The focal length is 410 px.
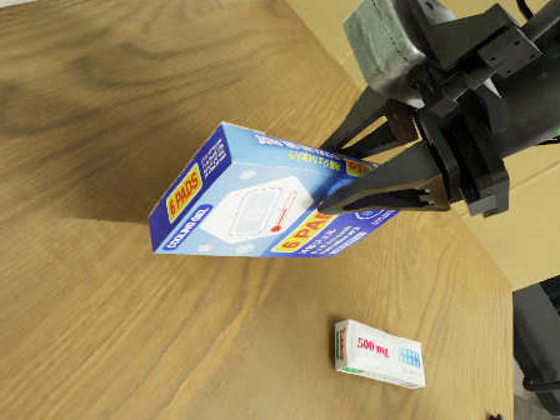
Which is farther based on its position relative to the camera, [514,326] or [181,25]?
[514,326]

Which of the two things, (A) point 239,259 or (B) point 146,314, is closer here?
(B) point 146,314

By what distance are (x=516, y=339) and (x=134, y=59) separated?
4.855 feet

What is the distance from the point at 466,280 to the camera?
716mm

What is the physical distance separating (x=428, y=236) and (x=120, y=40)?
0.541m

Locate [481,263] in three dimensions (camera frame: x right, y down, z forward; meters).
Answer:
(0.393, 0.104, 0.789)

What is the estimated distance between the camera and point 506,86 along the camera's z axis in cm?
20.3

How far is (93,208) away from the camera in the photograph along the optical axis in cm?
34.0

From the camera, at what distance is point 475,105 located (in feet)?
0.682

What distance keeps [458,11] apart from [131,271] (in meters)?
0.628

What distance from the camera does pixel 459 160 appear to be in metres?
0.239

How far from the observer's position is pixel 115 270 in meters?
0.329

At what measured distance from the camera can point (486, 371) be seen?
62.7 centimetres

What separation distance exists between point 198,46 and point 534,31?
0.447m

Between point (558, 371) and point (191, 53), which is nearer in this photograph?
point (191, 53)

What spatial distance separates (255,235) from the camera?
0.924ft

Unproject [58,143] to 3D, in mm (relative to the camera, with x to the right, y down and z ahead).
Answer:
(-185, -56, 346)
